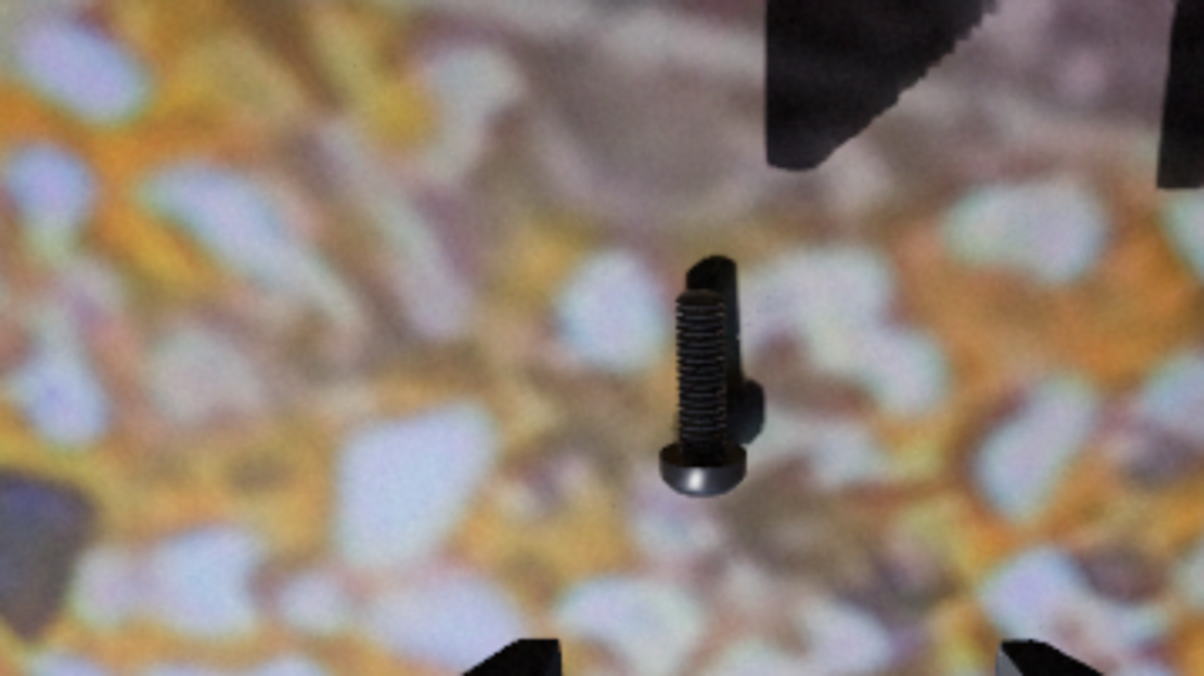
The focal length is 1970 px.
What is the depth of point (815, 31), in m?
0.14
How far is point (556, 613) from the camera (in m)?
0.17
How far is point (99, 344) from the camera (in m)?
0.16
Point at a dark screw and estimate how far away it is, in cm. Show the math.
Location: (711, 448)
Edge pixels: (702, 289), (702, 496)
Size in pixels = 496 - 289 = 207 px
Real size ~ 1.6 cm
Depth = focal length * real size / size in pixels = 1970 * 1.6 / 207 = 15.2 cm
